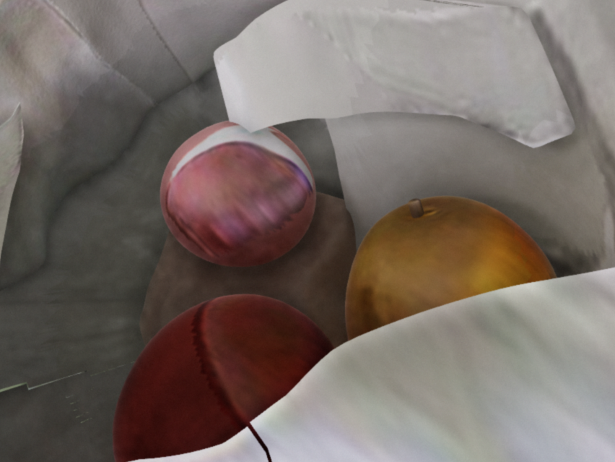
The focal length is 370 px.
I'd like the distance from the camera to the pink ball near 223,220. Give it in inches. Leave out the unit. 4.0
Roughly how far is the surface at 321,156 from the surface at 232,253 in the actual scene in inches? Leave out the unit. 2.7
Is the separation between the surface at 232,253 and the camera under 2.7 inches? No.
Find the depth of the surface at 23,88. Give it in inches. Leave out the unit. 4.5
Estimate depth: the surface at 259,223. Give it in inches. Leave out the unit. 4.1
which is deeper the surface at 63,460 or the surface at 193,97 surface at 193,97
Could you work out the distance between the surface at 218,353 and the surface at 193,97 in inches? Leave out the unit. 5.3
